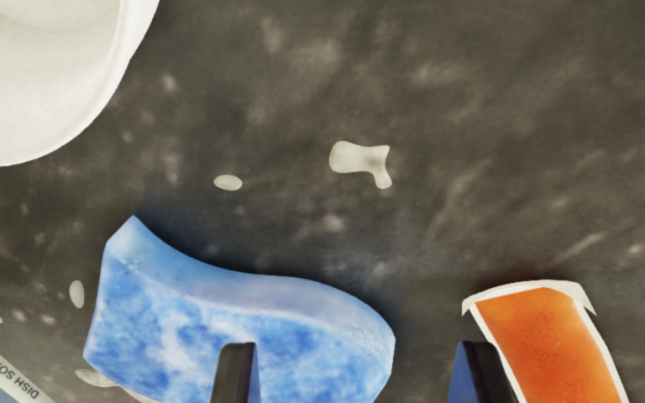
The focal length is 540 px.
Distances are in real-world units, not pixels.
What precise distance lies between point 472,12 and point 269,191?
0.085 metres

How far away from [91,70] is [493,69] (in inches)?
4.36

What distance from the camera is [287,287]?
194mm

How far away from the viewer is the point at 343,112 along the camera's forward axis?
0.532 ft

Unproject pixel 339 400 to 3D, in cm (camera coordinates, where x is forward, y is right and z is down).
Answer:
(20.0, 0.6, 7.4)

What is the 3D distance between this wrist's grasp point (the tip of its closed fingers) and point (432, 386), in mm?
123

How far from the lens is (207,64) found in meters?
0.164

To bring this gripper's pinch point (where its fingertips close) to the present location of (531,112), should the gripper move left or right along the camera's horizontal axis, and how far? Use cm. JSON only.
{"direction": "right", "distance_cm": 5.2}

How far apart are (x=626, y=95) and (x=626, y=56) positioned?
11 millimetres

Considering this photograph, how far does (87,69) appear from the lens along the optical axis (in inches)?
5.98

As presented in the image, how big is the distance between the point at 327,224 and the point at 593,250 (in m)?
0.085

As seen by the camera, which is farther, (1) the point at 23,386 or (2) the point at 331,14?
(1) the point at 23,386

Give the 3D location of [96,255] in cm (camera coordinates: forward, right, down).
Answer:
(21.7, -9.1, 2.2)

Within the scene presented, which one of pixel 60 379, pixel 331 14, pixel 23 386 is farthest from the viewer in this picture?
pixel 23 386

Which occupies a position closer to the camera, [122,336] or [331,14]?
[331,14]

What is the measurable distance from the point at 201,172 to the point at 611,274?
0.455 ft

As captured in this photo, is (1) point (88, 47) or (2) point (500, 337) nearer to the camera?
(1) point (88, 47)

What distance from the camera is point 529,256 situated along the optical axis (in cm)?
17.4

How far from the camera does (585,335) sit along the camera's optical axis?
182 millimetres

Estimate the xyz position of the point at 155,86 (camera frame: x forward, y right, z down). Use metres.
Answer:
(0.171, -0.053, -0.037)

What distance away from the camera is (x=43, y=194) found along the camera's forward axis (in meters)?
0.206

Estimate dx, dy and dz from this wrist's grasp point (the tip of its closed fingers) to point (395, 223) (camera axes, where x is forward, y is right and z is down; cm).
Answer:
(7.4, 1.8, -2.5)

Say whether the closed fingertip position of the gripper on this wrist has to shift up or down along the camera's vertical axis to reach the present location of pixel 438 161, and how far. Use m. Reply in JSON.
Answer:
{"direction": "up", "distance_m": 0.045}

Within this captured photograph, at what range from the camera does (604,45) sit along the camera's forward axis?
0.137 metres

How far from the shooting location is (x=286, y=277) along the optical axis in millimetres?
199

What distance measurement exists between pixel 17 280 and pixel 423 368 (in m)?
0.178

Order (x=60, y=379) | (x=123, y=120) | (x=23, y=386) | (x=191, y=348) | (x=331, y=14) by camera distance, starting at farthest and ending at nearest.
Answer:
(x=23, y=386)
(x=60, y=379)
(x=191, y=348)
(x=123, y=120)
(x=331, y=14)
